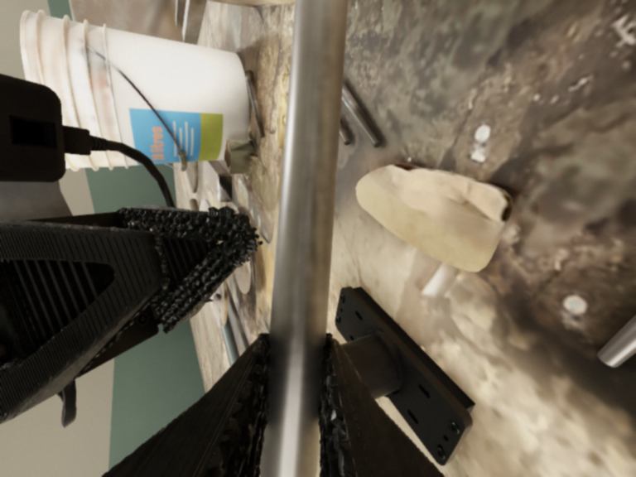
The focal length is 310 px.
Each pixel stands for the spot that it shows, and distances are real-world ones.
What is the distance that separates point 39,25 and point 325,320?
80.6 cm

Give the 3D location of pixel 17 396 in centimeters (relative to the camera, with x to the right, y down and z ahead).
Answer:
(-9.2, 4.8, 9.5)

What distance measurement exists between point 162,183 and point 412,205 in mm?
208

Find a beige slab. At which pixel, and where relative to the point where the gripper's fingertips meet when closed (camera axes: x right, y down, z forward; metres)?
(416, 203), offset (0.096, -0.066, 0.184)

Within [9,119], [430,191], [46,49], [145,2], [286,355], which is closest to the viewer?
[286,355]

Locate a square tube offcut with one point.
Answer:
(239,152)

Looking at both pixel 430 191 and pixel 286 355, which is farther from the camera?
pixel 430 191

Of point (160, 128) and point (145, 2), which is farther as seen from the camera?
point (145, 2)

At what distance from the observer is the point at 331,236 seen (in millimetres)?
78

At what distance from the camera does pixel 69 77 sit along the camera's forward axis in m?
0.562

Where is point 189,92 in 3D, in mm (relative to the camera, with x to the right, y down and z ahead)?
(-279, -316, 671)

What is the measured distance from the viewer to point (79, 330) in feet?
0.309

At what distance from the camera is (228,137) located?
757 millimetres

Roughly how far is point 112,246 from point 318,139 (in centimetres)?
6.7

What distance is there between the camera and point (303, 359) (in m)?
0.080

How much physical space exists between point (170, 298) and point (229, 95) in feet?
2.221

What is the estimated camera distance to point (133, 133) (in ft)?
2.144

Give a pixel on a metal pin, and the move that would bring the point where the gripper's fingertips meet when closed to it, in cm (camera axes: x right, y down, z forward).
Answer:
(365, 123), offset (6.0, -16.4, 25.3)

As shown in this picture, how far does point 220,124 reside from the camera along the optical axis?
0.726 metres

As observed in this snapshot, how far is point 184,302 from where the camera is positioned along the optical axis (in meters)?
0.154
